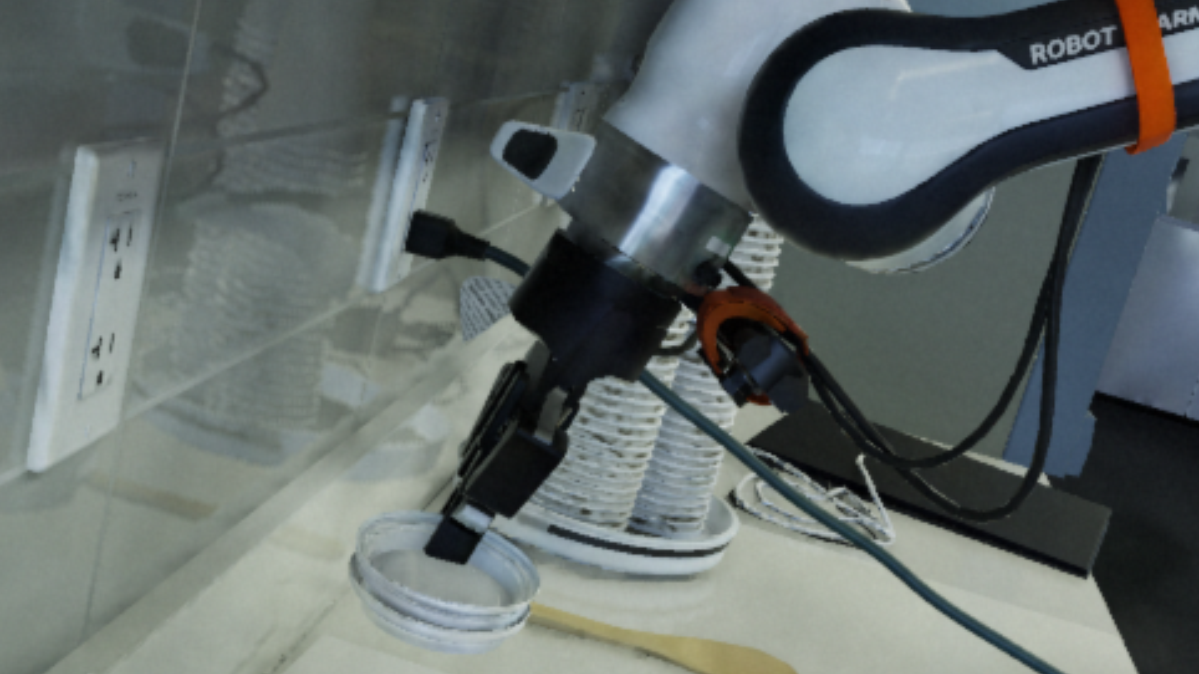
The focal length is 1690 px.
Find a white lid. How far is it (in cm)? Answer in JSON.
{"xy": [439, 605], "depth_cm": 78.9}
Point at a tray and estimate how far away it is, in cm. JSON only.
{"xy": [593, 543], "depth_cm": 125.9}
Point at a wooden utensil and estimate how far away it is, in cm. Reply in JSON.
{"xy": [702, 655], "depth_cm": 115.4}
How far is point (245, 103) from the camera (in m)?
0.698
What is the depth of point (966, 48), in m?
0.664
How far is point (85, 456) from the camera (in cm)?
64.0
